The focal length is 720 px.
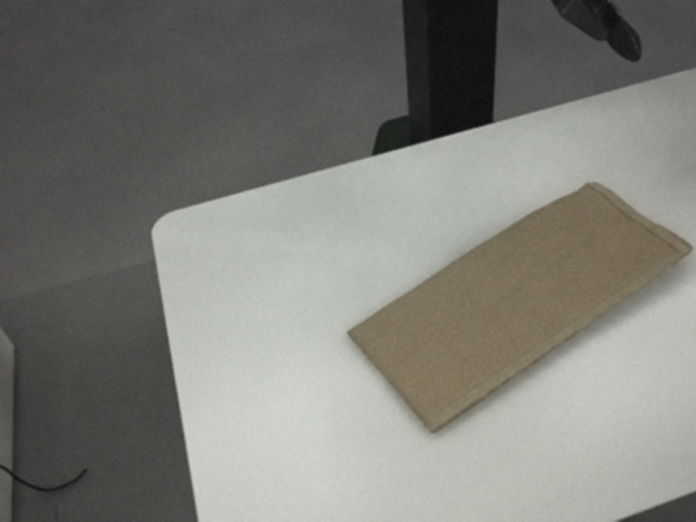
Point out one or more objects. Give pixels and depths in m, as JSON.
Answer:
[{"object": "long brown towel", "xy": [465, 311], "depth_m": 0.820}]

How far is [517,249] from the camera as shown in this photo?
0.860 metres

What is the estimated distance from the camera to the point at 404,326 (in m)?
0.816

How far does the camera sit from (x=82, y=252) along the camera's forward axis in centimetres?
213.6

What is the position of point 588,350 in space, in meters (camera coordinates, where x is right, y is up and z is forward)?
(0.264, -0.098, 0.784)

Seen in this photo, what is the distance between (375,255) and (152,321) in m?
1.159

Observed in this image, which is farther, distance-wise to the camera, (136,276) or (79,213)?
(79,213)

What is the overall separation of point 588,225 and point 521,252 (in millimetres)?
94

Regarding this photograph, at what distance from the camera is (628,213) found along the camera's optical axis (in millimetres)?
885

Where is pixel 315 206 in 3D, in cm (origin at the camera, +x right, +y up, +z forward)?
(-4.5, 7.5, 99.9)

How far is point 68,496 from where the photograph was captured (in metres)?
1.600

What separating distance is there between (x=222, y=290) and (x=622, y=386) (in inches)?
19.00

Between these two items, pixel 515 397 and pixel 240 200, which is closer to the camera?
pixel 515 397

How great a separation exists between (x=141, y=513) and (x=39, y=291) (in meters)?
0.792

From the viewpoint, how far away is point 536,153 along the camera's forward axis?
1029 millimetres

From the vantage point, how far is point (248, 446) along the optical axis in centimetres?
74.8

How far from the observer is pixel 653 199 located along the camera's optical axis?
0.938m

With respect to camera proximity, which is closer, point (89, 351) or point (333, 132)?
point (89, 351)
